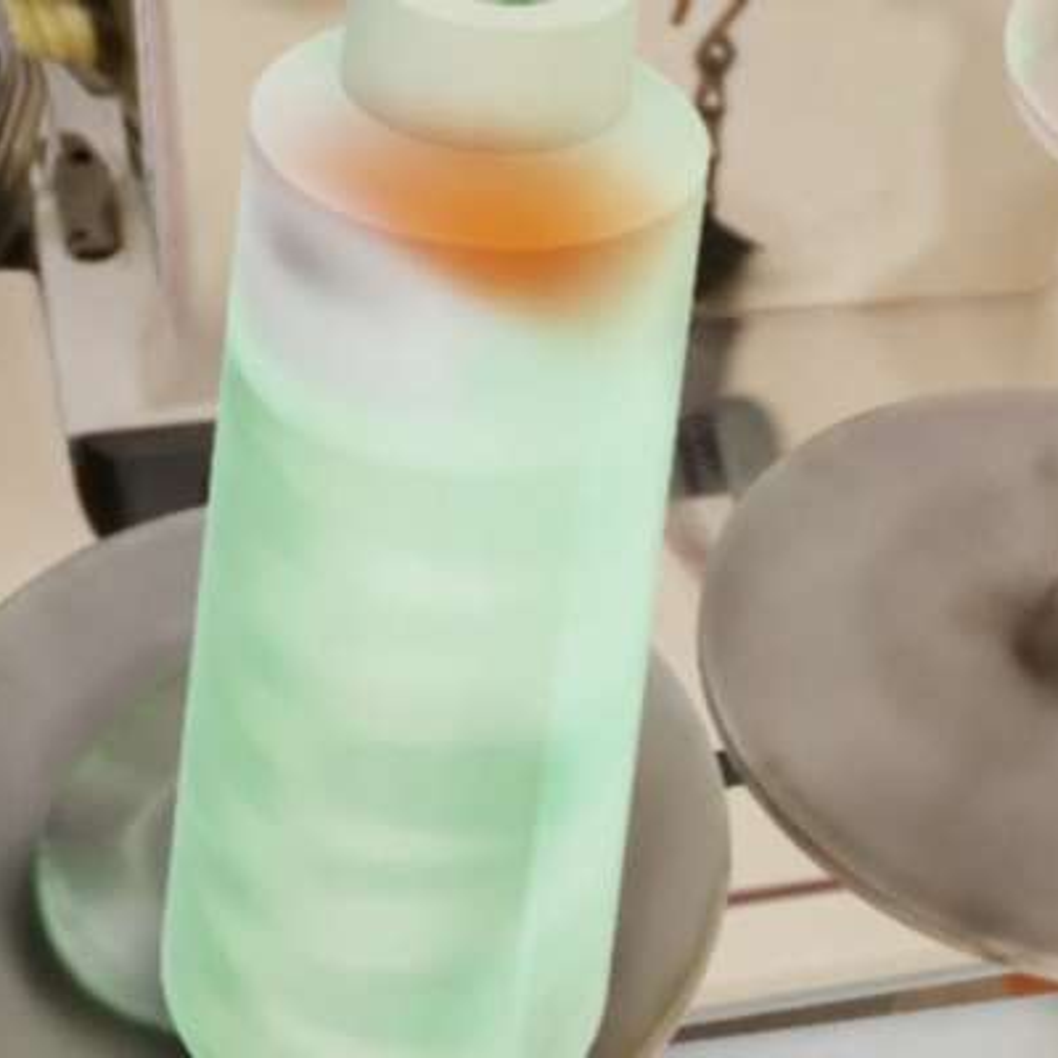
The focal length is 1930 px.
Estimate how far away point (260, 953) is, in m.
0.204
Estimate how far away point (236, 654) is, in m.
0.185
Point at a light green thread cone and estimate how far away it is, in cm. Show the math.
Location: (366, 755)
Endpoints: (209, 507), (660, 554)
Apparent size = sqrt((660 - 209)**2 + (554 - 507)**2) = 453 px
Physical size ~ 4.2 cm
Depth = focal length * physical size / apparent size = 1930 * 4.2 / 453 = 17.9 cm
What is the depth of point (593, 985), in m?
0.220
